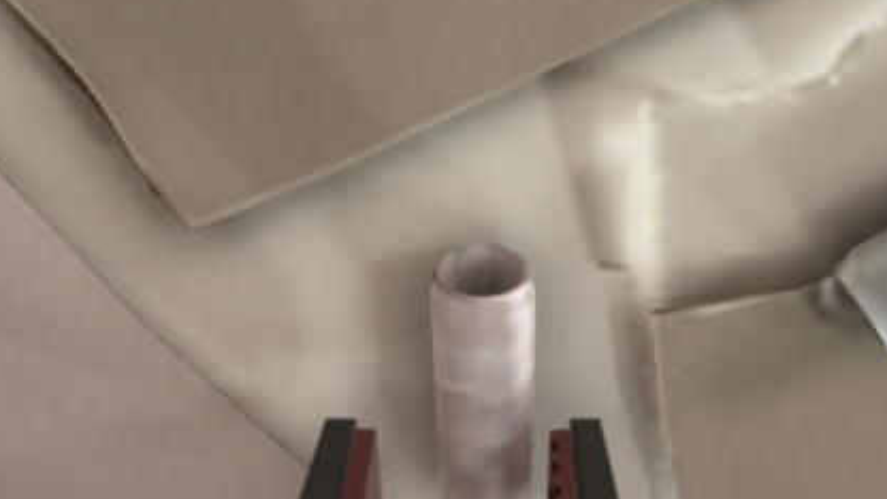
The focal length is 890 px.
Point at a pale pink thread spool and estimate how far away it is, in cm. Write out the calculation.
Location: (485, 376)
Edges: (435, 404), (533, 404)
Size in pixels = 533 - 435 = 98 px
True size ≈ 1.5 cm
Distance = focal length × true size / size in pixels = 890 × 1.5 / 98 = 13.6 cm
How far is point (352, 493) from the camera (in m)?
0.12
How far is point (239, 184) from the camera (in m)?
0.12
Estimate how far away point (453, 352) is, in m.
0.13
